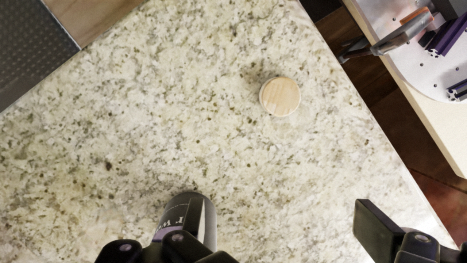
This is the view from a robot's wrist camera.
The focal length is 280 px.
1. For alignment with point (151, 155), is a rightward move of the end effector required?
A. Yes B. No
B.
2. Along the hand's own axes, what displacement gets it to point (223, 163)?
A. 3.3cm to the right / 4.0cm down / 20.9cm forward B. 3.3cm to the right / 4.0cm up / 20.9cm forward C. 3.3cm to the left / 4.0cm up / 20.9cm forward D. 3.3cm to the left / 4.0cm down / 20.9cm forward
D.
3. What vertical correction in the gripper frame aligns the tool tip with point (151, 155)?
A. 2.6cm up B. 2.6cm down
B.
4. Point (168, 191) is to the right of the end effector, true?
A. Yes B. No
B.
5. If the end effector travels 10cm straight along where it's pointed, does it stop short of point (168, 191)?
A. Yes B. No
A.
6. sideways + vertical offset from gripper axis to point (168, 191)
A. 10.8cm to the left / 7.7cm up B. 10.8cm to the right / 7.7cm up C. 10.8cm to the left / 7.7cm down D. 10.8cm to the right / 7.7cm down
C.
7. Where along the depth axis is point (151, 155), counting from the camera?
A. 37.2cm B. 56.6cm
A.
